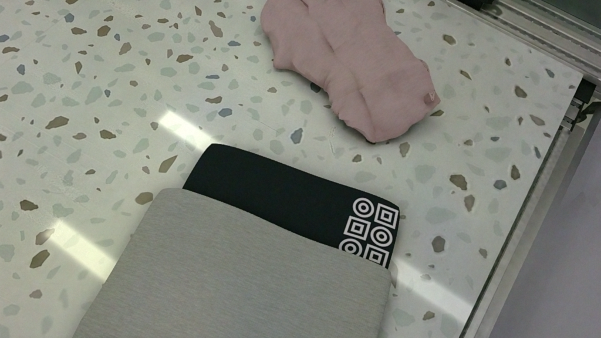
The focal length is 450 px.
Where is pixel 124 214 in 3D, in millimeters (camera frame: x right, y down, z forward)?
(-184, 47, 468)

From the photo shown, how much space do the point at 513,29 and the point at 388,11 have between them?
0.578 feet

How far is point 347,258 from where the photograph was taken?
17.06 inches

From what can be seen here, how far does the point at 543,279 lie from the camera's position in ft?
1.480

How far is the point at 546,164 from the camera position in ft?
1.811

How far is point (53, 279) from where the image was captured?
1.427 ft

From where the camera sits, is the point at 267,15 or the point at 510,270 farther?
the point at 267,15

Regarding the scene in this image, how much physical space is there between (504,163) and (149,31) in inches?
18.35

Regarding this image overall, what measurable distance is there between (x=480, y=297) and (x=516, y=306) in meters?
0.036

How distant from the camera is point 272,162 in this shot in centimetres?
48.9

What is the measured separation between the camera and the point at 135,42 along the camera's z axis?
56.6 centimetres

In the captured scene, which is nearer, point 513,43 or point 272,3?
point 272,3

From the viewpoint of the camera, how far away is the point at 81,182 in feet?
1.575

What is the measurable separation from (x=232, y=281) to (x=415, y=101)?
0.284 metres

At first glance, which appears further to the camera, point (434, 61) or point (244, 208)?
point (434, 61)

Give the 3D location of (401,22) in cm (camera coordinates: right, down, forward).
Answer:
(13.7, -20.1, 61.3)

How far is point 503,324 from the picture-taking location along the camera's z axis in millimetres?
478

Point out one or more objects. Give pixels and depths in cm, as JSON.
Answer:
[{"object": "pink cloth", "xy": [404, 90], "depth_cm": 51.5}]
